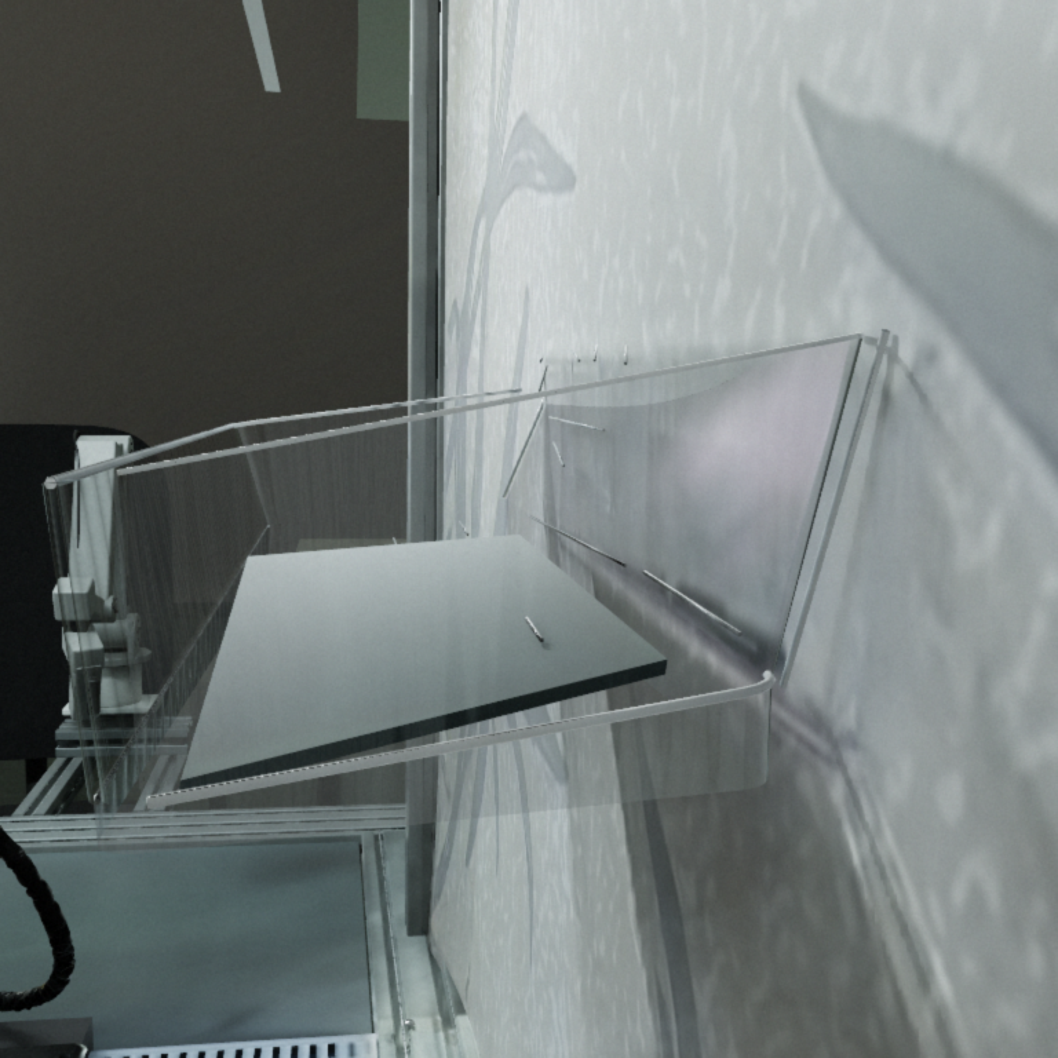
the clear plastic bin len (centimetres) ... 12.1
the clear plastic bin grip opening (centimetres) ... 7.2
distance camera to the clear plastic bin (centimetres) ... 19.7
